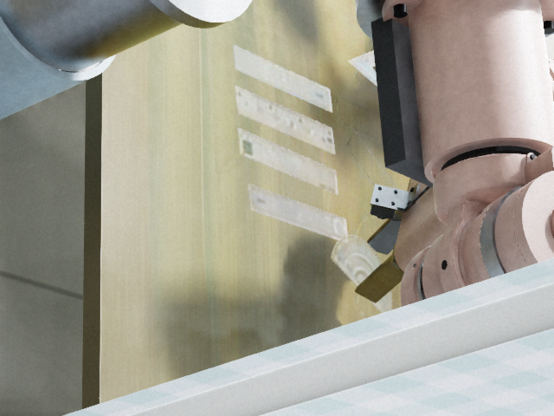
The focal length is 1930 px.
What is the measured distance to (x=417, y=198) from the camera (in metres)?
1.869

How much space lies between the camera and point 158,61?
1.876 m

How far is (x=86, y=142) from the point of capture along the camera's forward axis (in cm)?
178.8

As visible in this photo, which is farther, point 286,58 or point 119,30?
point 286,58

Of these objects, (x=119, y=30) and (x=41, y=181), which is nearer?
(x=119, y=30)

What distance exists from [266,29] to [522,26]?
0.744 meters

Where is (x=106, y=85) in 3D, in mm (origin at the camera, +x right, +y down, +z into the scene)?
(-159, -114, 1802)

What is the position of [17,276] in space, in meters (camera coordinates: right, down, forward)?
(-0.364, 0.095, 2.713)

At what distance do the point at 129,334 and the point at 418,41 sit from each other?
50.6 centimetres

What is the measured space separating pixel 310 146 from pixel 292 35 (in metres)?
0.126

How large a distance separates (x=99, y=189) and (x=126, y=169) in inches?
1.78

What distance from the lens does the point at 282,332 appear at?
1904 mm

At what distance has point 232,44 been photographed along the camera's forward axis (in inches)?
77.98

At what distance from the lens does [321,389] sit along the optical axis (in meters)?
1.047

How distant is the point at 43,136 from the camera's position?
2.842 meters

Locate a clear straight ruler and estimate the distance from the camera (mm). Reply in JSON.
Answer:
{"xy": [256, 152], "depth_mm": 1954}

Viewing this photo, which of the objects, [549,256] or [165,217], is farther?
[165,217]

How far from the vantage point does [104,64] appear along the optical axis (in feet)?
5.580
